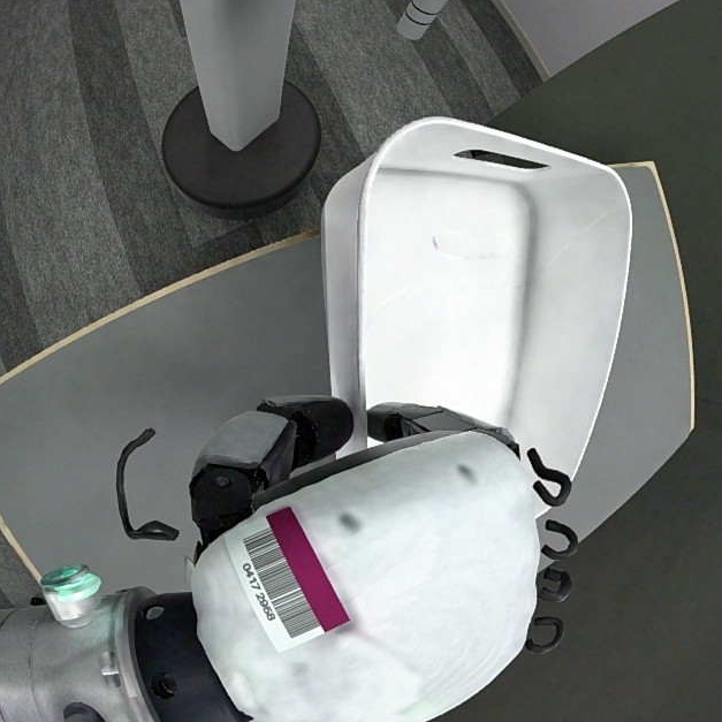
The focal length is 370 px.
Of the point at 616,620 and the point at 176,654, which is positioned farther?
the point at 616,620

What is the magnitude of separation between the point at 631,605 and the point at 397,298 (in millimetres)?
762

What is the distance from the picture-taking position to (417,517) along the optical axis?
7.2 centimetres

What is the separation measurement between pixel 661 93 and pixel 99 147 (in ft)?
5.508

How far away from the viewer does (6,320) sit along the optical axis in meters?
0.859

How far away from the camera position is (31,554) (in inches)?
11.86

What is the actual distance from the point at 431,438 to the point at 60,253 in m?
1.335

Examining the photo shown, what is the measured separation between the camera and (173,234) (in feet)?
3.273

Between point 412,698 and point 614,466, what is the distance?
0.633 meters

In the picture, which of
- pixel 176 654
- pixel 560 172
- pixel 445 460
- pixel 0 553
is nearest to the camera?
pixel 176 654

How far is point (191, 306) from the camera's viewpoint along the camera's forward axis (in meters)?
0.333

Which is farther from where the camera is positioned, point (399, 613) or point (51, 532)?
point (51, 532)

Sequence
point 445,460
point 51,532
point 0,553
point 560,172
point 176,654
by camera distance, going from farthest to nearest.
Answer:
1. point 0,553
2. point 51,532
3. point 560,172
4. point 445,460
5. point 176,654

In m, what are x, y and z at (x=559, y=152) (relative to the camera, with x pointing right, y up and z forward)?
(0.103, 0.108, 0.152)

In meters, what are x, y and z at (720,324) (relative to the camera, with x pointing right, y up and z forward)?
(1.032, 0.107, 0.701)

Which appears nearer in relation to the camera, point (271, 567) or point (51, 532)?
point (271, 567)

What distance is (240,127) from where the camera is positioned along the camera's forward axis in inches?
27.56

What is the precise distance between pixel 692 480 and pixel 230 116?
4.538 feet

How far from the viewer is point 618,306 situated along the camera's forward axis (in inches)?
8.68

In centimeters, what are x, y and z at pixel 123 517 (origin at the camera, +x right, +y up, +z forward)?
(-6.6, -4.3, 8.1)

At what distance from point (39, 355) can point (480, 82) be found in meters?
1.689

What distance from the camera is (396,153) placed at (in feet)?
0.553

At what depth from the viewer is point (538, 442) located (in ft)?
1.037
